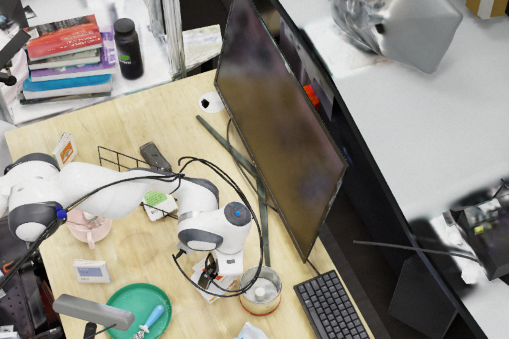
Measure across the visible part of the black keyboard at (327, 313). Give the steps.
Actual size ≈ 12.7 cm
Opposite edges: (309, 323), (351, 302)
Size in the image = √((351 − 309)² + (323 − 302)²) = 47 px
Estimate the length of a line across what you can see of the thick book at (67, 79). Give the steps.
Actual size ≈ 29.5 cm
Opposite edges: (22, 83), (112, 76)
Size in the image = √((112 − 22)² + (83 − 76)²) = 90 px
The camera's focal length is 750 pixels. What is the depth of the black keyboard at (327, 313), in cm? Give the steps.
Distance from the camera = focal length × actual size / size in the image = 750 × 12.7 / 47 = 202.7 cm
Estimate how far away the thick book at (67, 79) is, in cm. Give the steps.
Distance from the camera = focal length × actual size / size in the image = 750 × 29.5 / 90 = 245.8 cm
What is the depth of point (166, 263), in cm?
217.4
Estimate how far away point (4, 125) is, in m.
2.47
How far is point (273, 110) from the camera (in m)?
2.13
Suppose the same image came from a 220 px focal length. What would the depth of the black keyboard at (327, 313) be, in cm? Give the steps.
Distance from the camera = focal length × actual size / size in the image = 220 × 12.7 / 47 = 59.4 cm
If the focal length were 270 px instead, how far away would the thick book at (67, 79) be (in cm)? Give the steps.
Distance from the camera = focal length × actual size / size in the image = 270 × 29.5 / 90 = 88.5 cm
